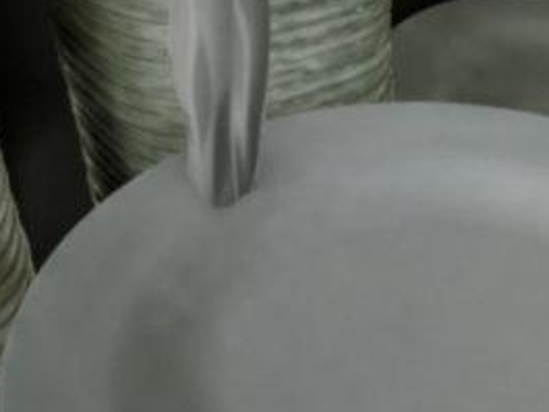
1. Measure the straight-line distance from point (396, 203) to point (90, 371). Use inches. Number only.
5.1
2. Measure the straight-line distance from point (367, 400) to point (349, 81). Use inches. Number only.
6.5
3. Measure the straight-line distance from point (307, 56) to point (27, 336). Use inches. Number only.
6.4
